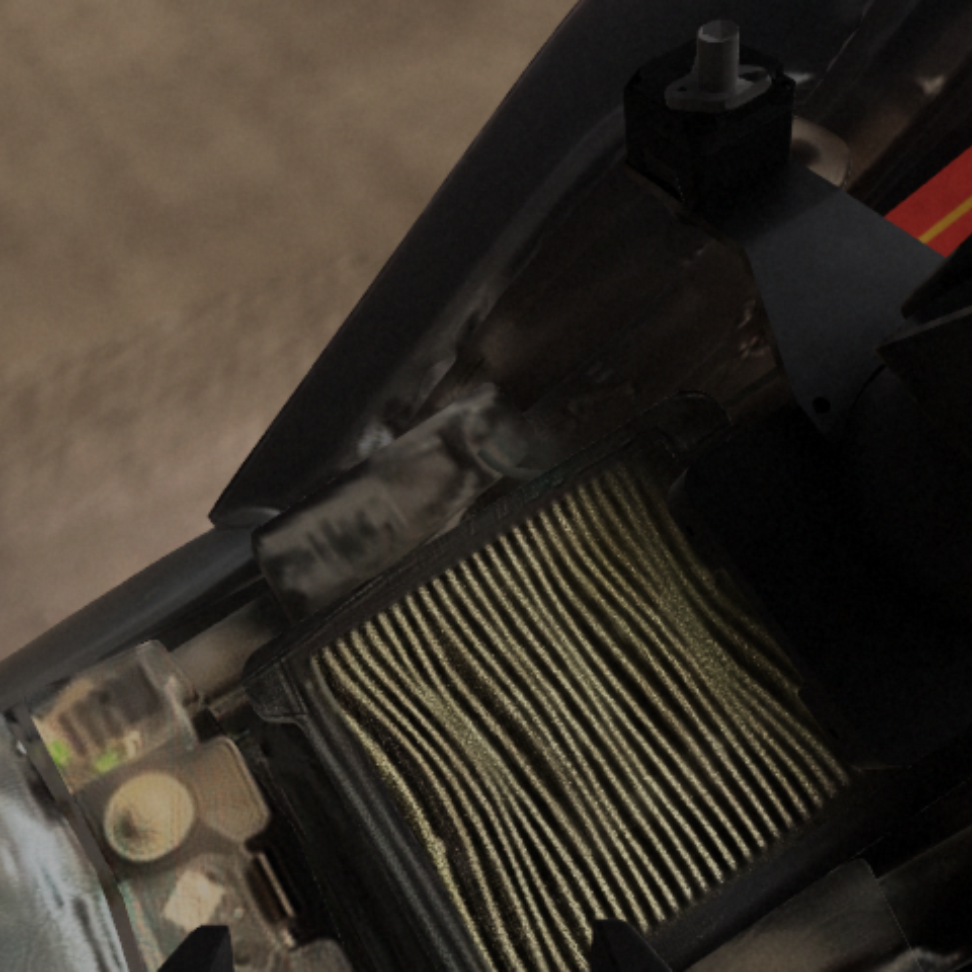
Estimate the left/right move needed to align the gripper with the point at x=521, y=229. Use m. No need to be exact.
right: 0.04 meters
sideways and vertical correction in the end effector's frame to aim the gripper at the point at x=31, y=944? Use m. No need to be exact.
left: 0.09 meters / down: 0.12 meters
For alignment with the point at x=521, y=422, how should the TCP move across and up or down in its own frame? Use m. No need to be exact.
right: 0.04 meters / down: 0.03 meters
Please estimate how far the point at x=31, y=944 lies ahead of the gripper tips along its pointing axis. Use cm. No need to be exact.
12 centimeters
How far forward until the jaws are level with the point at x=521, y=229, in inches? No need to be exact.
12 inches
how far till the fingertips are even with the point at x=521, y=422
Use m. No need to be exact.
0.27 meters
